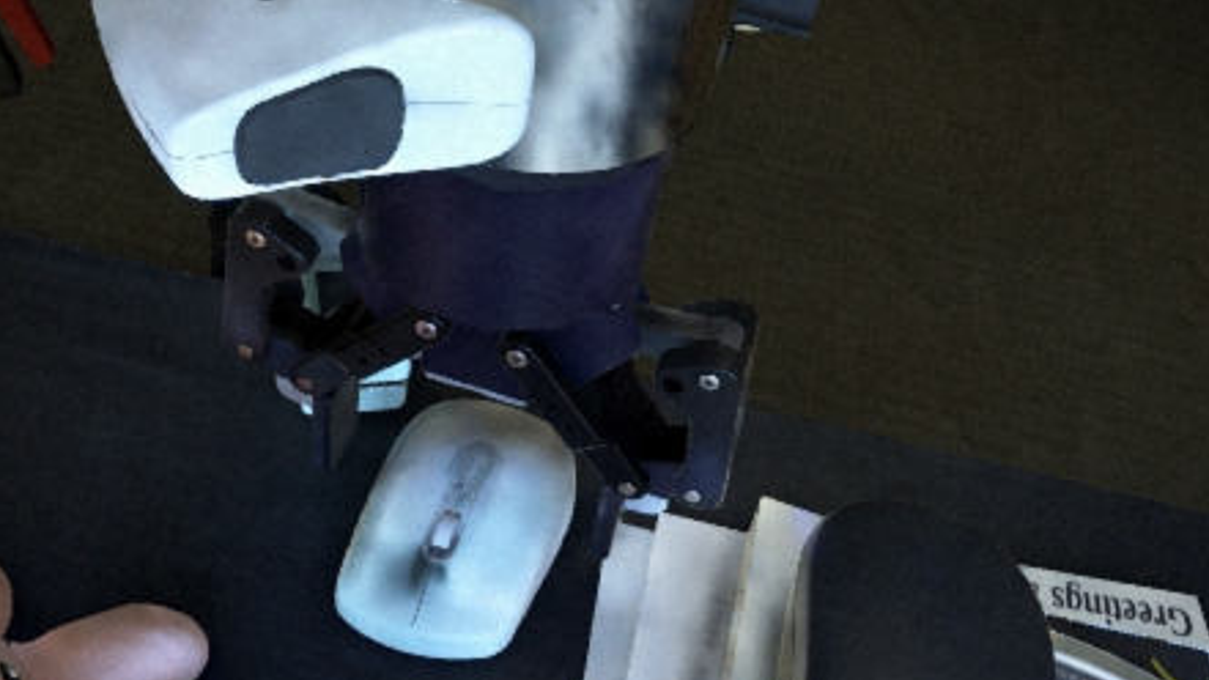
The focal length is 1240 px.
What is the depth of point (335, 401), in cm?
37.5
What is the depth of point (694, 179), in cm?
176.5
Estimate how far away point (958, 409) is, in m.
1.535
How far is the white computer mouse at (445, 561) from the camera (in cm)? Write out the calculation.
Actual size ≈ 8.8 cm
Edges: (405, 652), (515, 408)
Size in the image = √((515 - 405)² + (652 - 408)²) = 268 px
Depth = focal length × actual size / size in the image = 1240 × 8.8 / 268 = 40.7 cm
